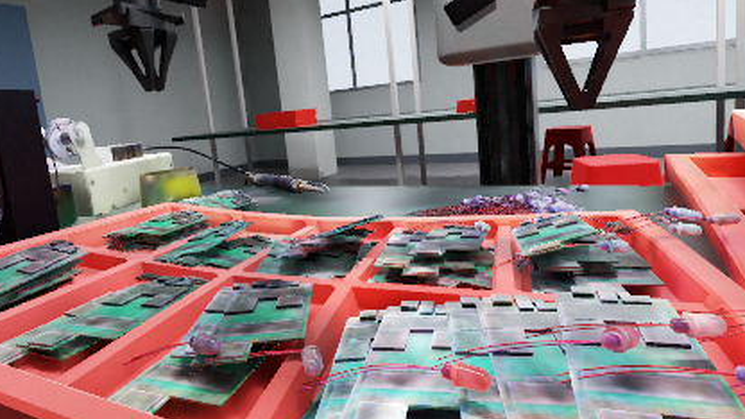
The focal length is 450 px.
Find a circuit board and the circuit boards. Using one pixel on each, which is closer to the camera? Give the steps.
Circuit board: at (138, 307), depth ~ 22.1 cm
Circuit boards: at (495, 337), depth ~ 15.7 cm
Compare the depths: 15.7 < 22.1
Closer to the camera: circuit boards
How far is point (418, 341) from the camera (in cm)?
17.3
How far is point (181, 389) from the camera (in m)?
0.155
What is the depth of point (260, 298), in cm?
21.0
